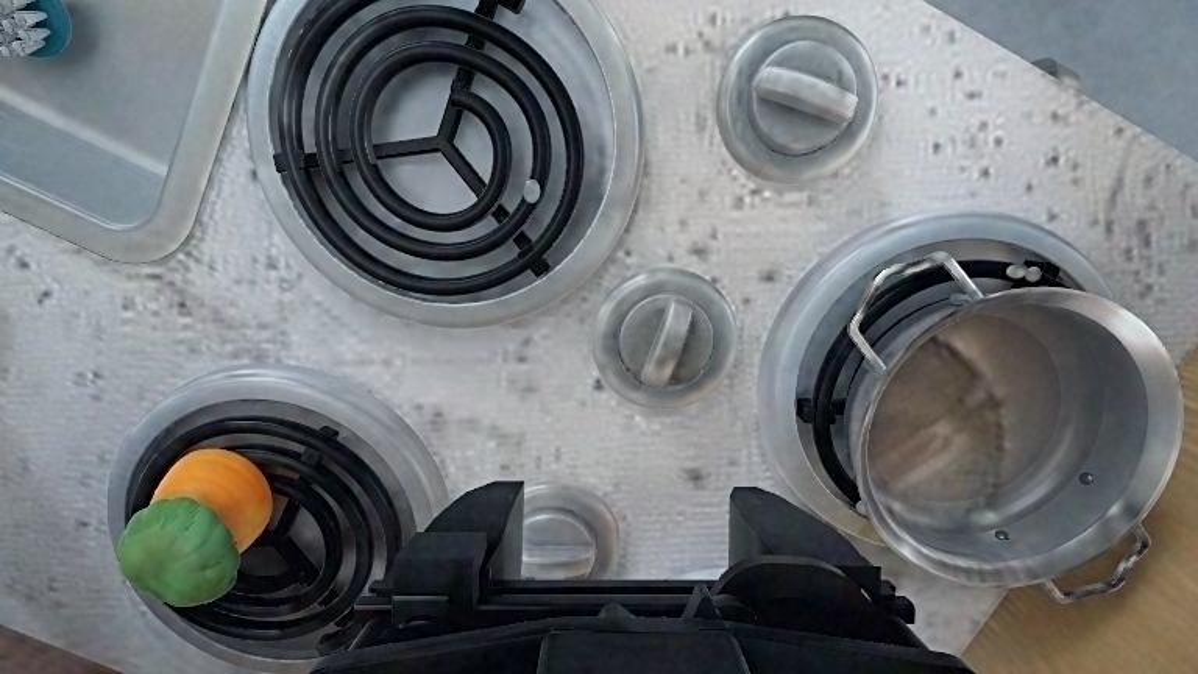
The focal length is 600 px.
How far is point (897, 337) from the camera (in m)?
0.194
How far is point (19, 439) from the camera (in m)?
0.241
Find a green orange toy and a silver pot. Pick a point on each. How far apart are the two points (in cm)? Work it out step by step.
Green orange toy: pixel (180, 567), depth: about 18.0 cm
Silver pot: pixel (1028, 470), depth: about 21.9 cm
Difference in the image plane: about 28.2 cm
Depth difference = 21.9 - 18.0 = 3.9 cm
Straight-line distance = sqrt(difference in the image plane^2 + depth difference^2) = sqrt(28.2^2 + 3.9^2) = 28.5 cm
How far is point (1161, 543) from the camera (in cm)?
20.8
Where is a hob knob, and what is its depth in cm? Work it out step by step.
Position in the image: (794, 106)
Edges: (776, 48), (825, 144)
Apparent size = sqrt((825 - 776)^2 + (144 - 48)^2) = 108 px
Actual size: about 3.5 cm
Distance = focal length * actual size / apparent size = 600 * 3.5 / 108 = 19.4 cm
